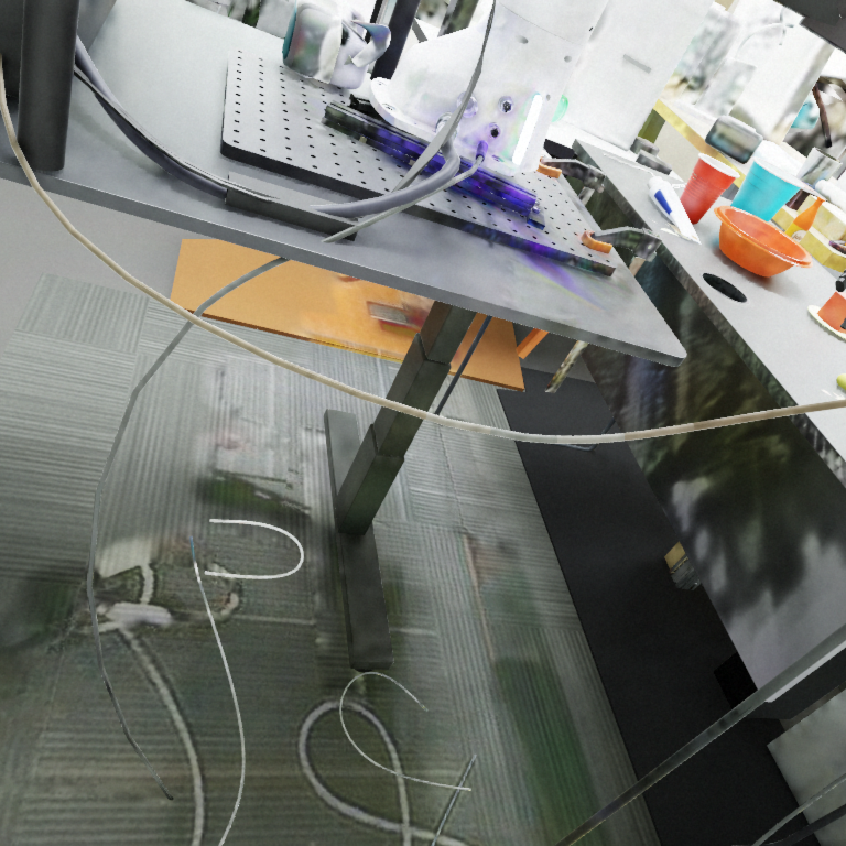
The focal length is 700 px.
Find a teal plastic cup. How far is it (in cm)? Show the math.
Pixel: (776, 185)
Edges: (743, 181), (787, 202)
Apparent span = sqrt((787 - 743)**2 + (202 - 181)**2) = 49 px
True span ~ 8.3 cm
Depth = focal length * true span / apparent span = 700 * 8.3 / 49 = 118.6 cm
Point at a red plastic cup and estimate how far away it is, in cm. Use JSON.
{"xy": [717, 177], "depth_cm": 115.8}
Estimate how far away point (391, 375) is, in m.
1.859
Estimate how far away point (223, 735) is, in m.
1.009
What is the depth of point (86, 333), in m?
1.521
